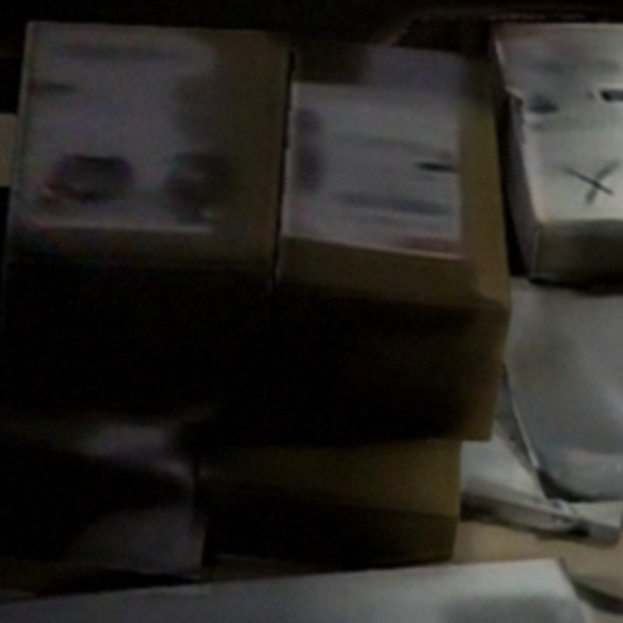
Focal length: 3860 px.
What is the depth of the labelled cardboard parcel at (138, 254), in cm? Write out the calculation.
Physical span ≈ 16.8 cm
Edges: (126, 413), (156, 28)
Apparent span = √((156 − 126)² + (413 − 28)²) = 386 px
Depth = focal length × physical span / apparent span = 3860 × 16.8 / 386 = 168.0 cm
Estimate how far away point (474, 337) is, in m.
1.54
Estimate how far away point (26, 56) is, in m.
1.60
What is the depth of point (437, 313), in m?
1.53
